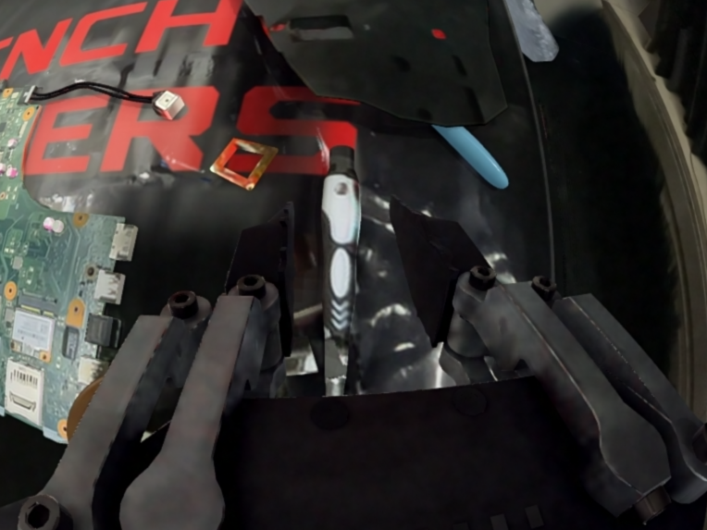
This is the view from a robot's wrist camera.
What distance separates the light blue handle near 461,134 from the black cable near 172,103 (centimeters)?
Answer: About 14.0 cm
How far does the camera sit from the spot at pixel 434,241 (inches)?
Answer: About 3.5 in
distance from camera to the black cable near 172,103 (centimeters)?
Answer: About 16.0 cm
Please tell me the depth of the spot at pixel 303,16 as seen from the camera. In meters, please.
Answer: About 0.164 m
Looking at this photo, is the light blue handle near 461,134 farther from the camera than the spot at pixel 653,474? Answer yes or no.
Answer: Yes
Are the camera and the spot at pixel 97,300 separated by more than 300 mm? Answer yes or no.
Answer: No
